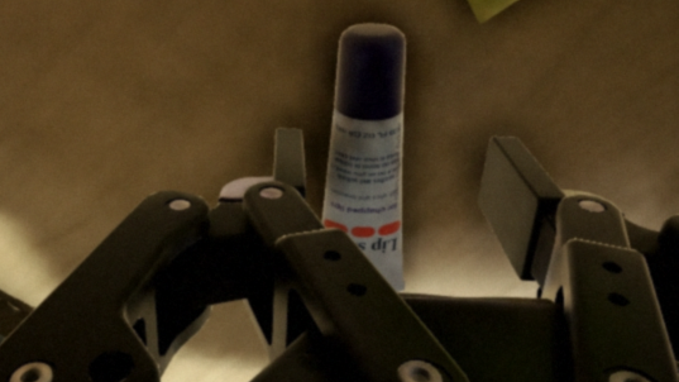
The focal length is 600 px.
Where does pixel (640,104) sit, left or right, with respect to the gripper? Return JSON. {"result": "right"}
Find the gripper displacement, left-right and up-down in the camera view, that aligns it with pixel (626,154). (in centimeters) Return JSON. Use signs: + is right and up. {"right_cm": 6.8, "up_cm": 0.1}
Along the approach vector, what's the offset from the TCP to pixel (626,154) in centimeters? Return JSON. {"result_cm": 0.5}
